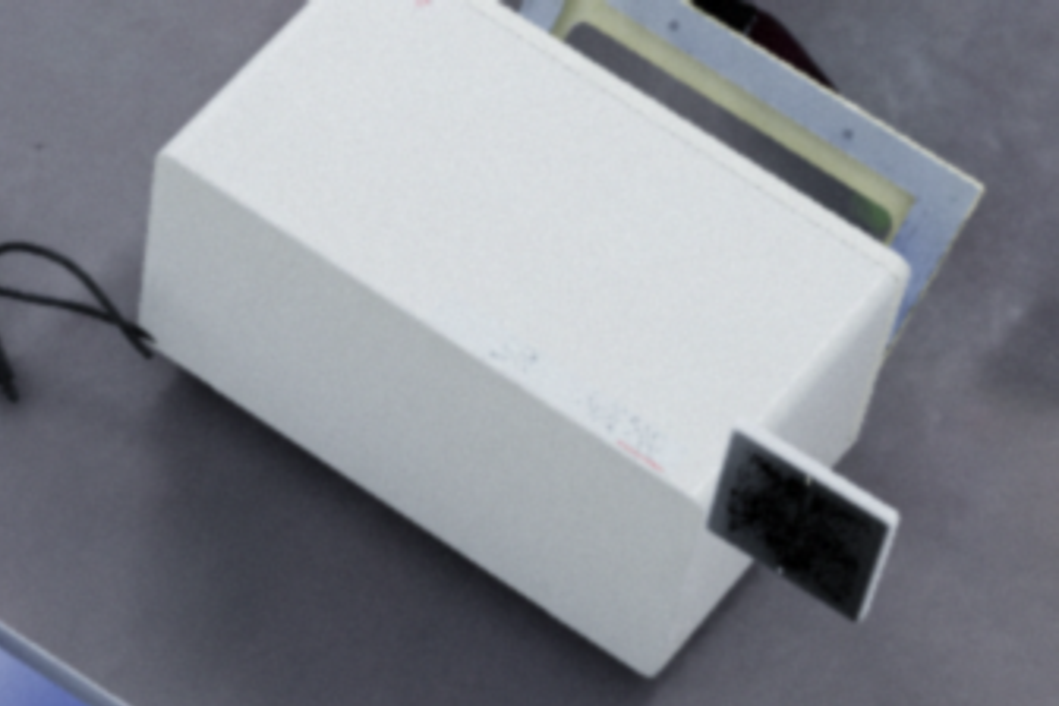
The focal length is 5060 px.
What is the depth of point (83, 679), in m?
2.791
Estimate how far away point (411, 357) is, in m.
2.719
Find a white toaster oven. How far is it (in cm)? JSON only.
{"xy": [348, 222], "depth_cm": 272.2}
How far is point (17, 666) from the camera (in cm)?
366.6
